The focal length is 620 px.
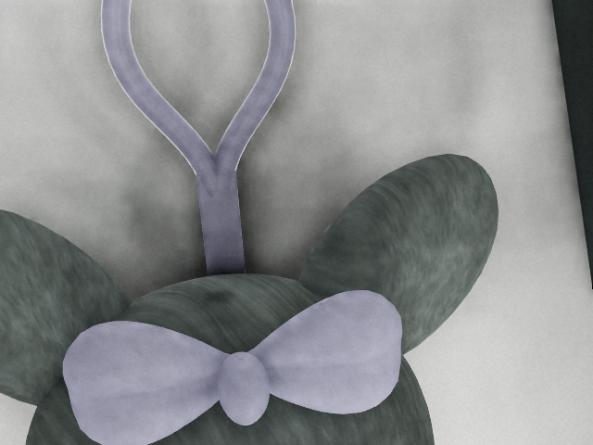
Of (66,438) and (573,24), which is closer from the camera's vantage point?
(66,438)

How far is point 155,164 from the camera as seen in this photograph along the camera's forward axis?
4.19 inches

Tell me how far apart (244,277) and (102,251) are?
0.033 meters

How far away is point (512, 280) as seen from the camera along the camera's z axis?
0.405 ft

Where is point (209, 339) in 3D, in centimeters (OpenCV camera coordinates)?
(-1.1, 1.5, 7.9)

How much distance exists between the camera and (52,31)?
3.84 inches

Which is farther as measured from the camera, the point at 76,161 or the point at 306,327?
the point at 76,161

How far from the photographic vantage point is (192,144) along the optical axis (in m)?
0.090

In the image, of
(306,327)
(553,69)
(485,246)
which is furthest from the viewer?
(553,69)

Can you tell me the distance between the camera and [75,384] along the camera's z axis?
6.7 centimetres

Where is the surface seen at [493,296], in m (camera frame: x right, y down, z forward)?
(0.040, 0.015, 0.124)

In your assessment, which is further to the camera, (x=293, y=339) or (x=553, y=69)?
(x=553, y=69)

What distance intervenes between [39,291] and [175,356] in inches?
0.97

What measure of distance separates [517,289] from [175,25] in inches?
3.24

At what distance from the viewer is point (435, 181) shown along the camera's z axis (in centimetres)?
8.6

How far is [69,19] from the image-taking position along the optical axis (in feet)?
0.320

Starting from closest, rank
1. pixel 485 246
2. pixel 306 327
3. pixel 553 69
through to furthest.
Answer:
pixel 306 327 → pixel 485 246 → pixel 553 69

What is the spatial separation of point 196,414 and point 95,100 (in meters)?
0.056

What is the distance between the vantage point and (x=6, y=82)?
99 millimetres

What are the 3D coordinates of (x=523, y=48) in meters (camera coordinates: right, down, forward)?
(0.040, -0.031, 0.109)

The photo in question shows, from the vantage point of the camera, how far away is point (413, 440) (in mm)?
86

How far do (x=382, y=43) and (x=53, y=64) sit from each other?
54mm

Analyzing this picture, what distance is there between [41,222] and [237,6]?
5.0 cm
